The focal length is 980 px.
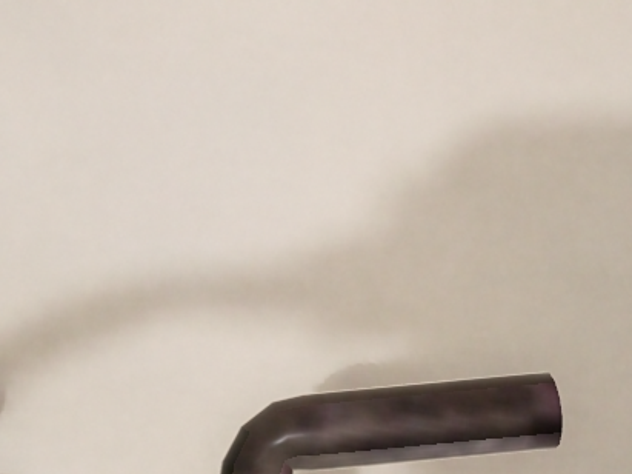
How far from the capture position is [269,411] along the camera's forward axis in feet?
0.315

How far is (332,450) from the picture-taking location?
94 mm

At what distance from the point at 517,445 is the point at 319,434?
0.020m

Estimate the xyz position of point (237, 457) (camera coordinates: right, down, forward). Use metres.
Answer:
(-0.008, 0.021, 0.094)

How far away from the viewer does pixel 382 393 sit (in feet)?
0.318

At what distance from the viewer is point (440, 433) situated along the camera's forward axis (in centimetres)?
9.5

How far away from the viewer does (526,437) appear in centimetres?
9.6

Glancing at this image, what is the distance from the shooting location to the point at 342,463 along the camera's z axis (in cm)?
9.6

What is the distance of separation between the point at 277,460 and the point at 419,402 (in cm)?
1.5

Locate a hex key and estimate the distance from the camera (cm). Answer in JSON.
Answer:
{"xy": [348, 433], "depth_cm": 9.4}

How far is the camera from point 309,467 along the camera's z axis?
0.095m

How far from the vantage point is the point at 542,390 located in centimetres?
9.7

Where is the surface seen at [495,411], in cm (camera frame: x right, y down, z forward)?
(1.8, 1.7, 9.6)

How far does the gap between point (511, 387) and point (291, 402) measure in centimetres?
2.2
